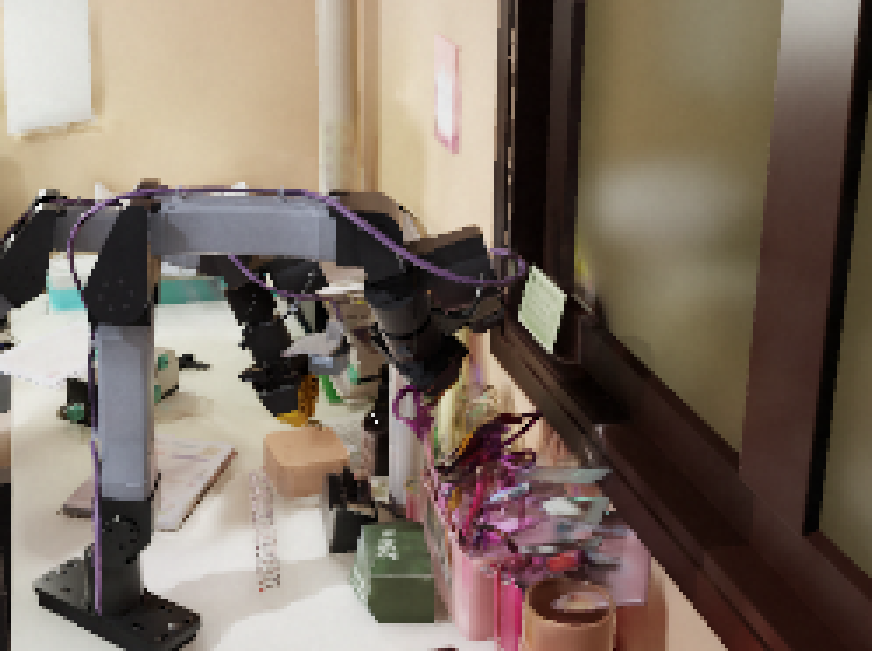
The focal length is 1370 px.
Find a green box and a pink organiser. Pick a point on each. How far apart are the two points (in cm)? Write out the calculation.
Green box: pixel (386, 565), depth ≈ 146.8 cm
Pink organiser: pixel (488, 586), depth ≈ 141.4 cm
Offset across the image ≈ 10.1 cm
Depth offset = 146.8 - 141.4 = 5.4 cm
Distance = √(offset across the image² + depth offset²) = √(10.1² + 5.4²) = 11.5 cm
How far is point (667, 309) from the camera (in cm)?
136.3
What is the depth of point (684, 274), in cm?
131.8
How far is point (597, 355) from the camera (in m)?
1.523
